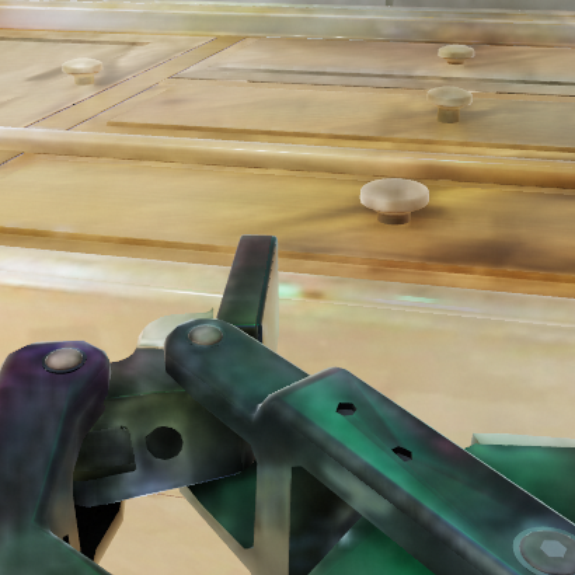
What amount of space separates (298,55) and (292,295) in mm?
656

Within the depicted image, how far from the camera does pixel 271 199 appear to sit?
455mm

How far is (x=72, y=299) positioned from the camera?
271mm

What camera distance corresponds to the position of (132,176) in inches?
19.60

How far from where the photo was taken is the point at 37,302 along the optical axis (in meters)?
0.275

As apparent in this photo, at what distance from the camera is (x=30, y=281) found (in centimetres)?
27.4

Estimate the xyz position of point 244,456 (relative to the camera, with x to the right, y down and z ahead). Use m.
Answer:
(-0.006, 0.025, 0.119)

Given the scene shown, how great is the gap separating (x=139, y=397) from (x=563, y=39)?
3.065ft

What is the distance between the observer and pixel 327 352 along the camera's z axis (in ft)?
0.833

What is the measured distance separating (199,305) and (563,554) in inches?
7.78

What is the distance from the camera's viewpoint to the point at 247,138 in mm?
586

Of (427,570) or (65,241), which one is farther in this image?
(65,241)

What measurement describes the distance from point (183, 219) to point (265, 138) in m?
0.175

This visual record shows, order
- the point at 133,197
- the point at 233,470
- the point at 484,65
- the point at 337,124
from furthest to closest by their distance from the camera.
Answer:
the point at 484,65 > the point at 337,124 > the point at 133,197 > the point at 233,470

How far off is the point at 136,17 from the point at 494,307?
0.924 m

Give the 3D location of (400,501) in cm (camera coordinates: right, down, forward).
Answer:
(1.1, 2.1, 7.8)

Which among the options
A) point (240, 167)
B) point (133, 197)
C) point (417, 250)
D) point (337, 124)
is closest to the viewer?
point (417, 250)

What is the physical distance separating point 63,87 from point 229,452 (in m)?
0.697

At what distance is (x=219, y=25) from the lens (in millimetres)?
1028

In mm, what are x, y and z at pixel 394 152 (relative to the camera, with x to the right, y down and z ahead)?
(67, -85, 509)

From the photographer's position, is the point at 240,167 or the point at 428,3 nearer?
the point at 240,167

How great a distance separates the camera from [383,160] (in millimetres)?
507

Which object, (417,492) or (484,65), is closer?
(417,492)
